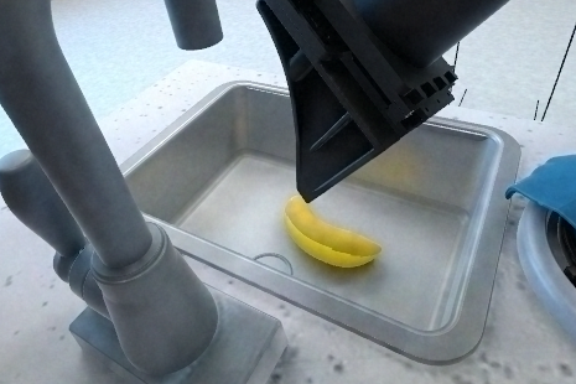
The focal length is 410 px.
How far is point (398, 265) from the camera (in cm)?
29.5
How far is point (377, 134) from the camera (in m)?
0.192
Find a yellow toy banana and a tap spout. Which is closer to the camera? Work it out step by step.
Yellow toy banana: pixel (340, 253), depth ~ 28.4 cm
Tap spout: pixel (51, 104), depth ~ 10.5 cm
Compare the depths: 10.5 < 28.4
Closer to the camera: tap spout
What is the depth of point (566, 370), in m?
0.170
